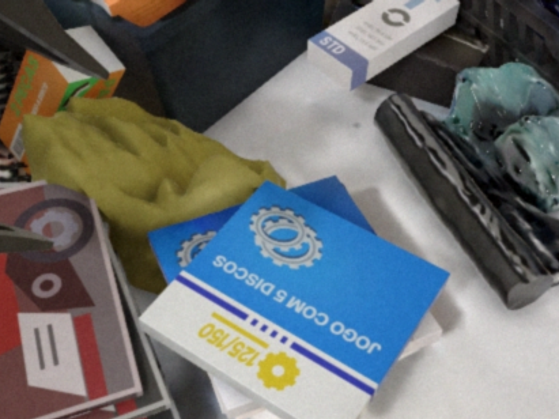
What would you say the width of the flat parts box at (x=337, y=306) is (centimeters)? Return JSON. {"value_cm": 12.8}
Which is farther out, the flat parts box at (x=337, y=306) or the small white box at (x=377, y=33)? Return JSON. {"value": "small white box"}
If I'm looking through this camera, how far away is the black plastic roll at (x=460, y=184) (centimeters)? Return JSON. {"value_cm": 51.2}
